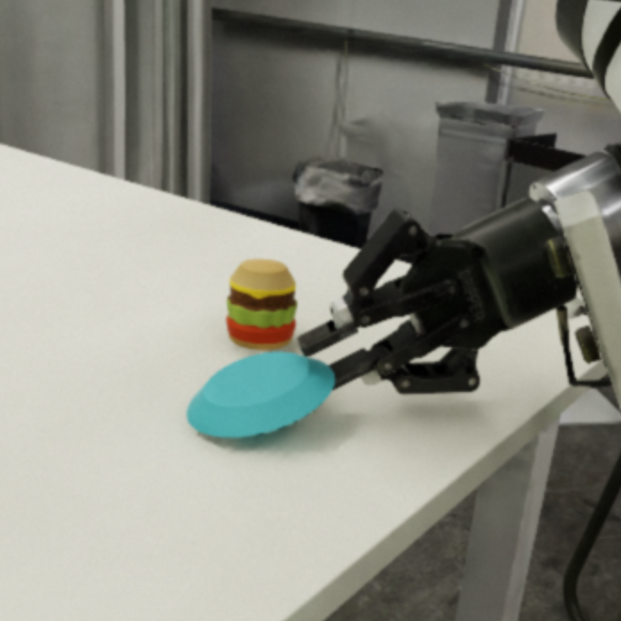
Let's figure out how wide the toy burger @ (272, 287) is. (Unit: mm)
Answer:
51 mm.
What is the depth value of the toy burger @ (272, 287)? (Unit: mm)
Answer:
636 mm.
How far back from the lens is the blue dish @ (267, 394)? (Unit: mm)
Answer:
525 mm.
